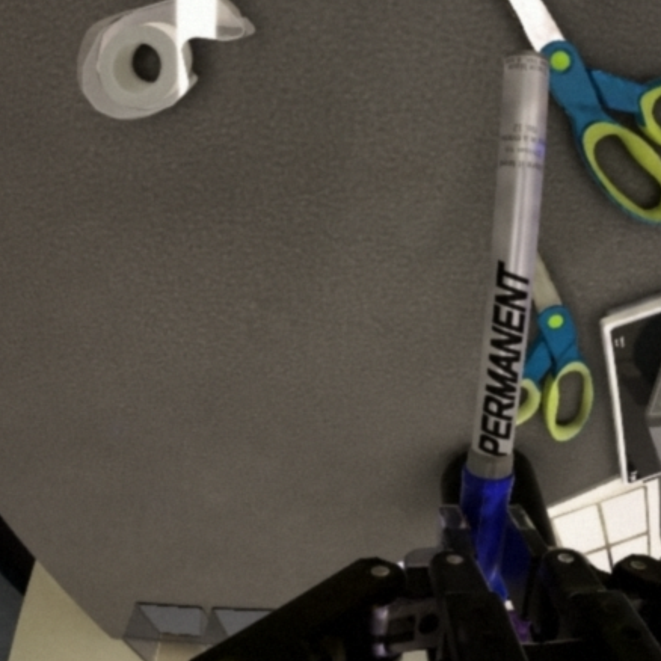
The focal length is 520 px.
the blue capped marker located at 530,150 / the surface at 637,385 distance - 27.3 centimeters
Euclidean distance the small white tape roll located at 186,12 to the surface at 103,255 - 15.4 centimeters
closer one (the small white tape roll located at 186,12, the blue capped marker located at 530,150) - the blue capped marker
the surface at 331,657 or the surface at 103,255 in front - the surface at 331,657
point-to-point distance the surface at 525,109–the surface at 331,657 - 13.7 centimeters
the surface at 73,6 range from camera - 21.5 centimeters
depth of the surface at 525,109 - 12.2 centimeters
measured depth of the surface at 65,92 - 24.2 centimeters
